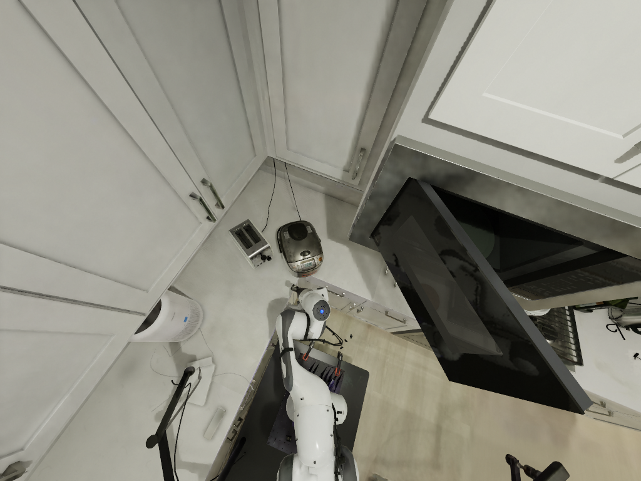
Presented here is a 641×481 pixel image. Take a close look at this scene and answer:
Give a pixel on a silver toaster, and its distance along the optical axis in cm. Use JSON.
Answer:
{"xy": [240, 235], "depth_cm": 125.8}

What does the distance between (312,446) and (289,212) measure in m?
1.249

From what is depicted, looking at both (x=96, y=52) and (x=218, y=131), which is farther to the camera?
(x=218, y=131)

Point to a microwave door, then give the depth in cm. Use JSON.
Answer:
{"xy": [462, 328], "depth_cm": 49.8}

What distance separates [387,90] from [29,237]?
34.23 inches

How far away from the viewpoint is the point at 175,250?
692 mm

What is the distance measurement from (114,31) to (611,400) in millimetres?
2485

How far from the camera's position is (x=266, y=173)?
165.2cm

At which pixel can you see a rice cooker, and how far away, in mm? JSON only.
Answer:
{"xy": [299, 240], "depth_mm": 1182}

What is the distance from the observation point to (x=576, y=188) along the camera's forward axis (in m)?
0.418

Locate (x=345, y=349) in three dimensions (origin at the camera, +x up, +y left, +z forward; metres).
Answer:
(-1.051, -0.244, 1.997)

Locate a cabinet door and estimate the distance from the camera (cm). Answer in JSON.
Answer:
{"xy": [181, 74], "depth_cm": 49.2}

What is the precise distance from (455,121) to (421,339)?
1.759 metres

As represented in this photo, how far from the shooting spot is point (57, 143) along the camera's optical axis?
1.130 feet

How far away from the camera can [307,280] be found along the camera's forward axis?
5.042ft

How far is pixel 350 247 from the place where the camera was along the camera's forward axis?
4.704ft

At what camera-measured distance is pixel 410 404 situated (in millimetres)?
1854

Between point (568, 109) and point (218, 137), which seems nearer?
point (568, 109)

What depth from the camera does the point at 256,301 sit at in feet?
4.002

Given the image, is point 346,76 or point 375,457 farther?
point 375,457

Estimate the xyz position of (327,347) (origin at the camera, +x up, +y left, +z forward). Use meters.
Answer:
(-1.029, -0.069, 1.989)
